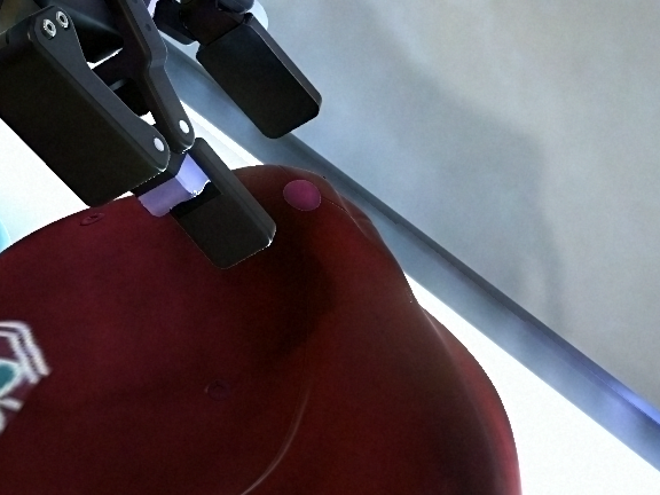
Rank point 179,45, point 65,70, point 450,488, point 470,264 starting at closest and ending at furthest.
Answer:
point 65,70
point 450,488
point 470,264
point 179,45

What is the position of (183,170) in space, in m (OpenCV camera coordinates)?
(-0.042, -0.022, 1.015)

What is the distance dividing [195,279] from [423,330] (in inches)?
2.94

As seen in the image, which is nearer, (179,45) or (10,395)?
(10,395)

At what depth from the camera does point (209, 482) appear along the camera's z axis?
3.485 feet

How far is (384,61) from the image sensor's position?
1.238m

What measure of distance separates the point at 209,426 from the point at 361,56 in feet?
0.708

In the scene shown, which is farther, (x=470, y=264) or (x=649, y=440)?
(x=470, y=264)

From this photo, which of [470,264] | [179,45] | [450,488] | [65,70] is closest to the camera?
[65,70]

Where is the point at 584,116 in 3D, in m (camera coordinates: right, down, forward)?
(0.082, -0.042, 1.144)

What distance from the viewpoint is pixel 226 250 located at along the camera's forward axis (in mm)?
1037

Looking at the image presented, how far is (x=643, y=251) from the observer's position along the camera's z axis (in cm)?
112.4

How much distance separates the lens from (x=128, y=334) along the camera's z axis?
109.0 cm

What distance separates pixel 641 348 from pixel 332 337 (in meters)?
0.119

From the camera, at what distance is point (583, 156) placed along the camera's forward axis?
114.6 cm

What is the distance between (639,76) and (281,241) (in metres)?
0.130

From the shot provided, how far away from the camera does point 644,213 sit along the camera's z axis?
1.122 meters

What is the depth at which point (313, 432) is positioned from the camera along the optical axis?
1052mm

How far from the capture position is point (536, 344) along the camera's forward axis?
1161mm

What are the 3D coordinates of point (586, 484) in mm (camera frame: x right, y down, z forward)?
(86, 79, 1192)

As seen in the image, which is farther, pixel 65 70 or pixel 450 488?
pixel 450 488

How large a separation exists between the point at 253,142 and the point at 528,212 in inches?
5.97

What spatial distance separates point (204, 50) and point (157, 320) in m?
0.084
